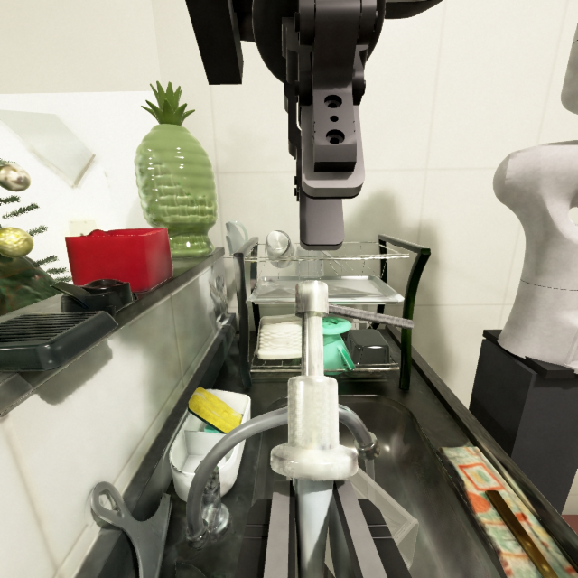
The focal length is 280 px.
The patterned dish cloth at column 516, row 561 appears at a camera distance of 34.1 cm.
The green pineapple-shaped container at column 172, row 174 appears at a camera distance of 65.7 cm.
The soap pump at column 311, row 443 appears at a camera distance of 8.5 cm.
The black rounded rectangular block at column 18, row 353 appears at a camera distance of 22.5 cm.
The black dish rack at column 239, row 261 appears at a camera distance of 58.8 cm.
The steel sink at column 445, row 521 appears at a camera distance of 46.3 cm.
